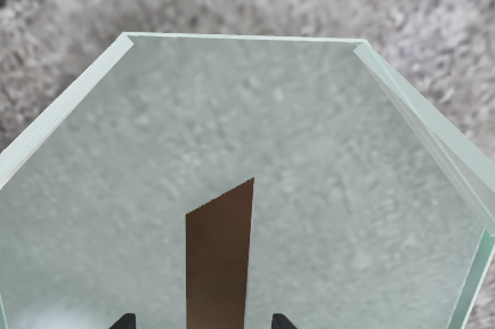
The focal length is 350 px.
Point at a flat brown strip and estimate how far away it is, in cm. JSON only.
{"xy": [222, 277], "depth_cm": 9.8}
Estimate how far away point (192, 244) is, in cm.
9.5
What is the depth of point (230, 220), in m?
0.092
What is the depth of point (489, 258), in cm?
9.6
